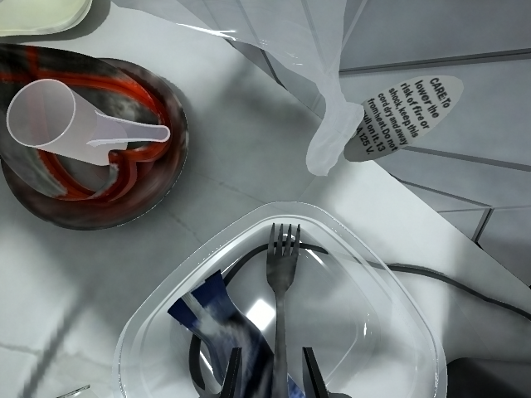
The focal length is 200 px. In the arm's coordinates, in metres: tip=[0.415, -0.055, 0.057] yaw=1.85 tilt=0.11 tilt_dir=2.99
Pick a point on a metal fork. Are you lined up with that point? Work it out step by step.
Metal fork: pixel (277, 267)
Going straight down, the gripper lands at: (268, 327)
Offset right in the picture: about 0.008 m
Offset up in the picture: about 0.049 m
Picture right, in the arm's axes = (cos(yaw), sin(yaw)) = (cos(1.85), sin(1.85)) = (-0.276, 0.961)
Picture up, in the arm's axes = (-sin(yaw), cos(yaw)) = (-0.961, -0.276)
Move = offset right * picture right + offset up * picture up = 0.008 * (-0.276, 0.961) + 0.049 * (-0.961, -0.276) = (-0.049, -0.006) m
Goal = tip + move = (0.415, -0.055) + (-0.049, -0.006) = (0.366, -0.061) m
Distance to move = sqrt((-0.049)^2 + (-0.006)^2) = 0.049 m
Lined up (within 0.02 m)? 0.049 >= 0.02, so no
